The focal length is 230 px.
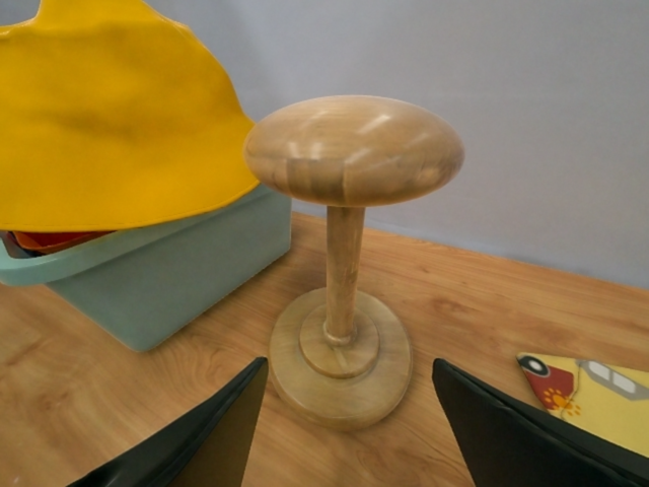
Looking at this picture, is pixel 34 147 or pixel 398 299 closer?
pixel 34 147

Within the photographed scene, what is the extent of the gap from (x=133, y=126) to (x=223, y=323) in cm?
21.6

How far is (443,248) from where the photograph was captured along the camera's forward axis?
16.00 inches

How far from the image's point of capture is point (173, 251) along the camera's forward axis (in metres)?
0.218

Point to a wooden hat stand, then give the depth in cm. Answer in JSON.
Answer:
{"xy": [357, 140], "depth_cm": 8.4}

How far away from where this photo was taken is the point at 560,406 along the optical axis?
7.70 inches

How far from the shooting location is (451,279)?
1.114 feet

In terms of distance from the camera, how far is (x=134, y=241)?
0.177 metres

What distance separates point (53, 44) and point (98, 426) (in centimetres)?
28.6

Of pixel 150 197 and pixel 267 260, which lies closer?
pixel 150 197

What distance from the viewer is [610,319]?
281mm

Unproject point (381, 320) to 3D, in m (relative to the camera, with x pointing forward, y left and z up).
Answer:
(0.258, -0.065, -0.087)

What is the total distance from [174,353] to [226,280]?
0.093 m

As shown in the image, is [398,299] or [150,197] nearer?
[150,197]

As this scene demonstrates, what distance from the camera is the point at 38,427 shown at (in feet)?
0.631

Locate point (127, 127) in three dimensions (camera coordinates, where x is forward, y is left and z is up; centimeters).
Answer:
(15.7, 13.7, 8.1)

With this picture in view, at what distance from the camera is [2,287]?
1.076ft

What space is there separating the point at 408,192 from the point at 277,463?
21.8 cm
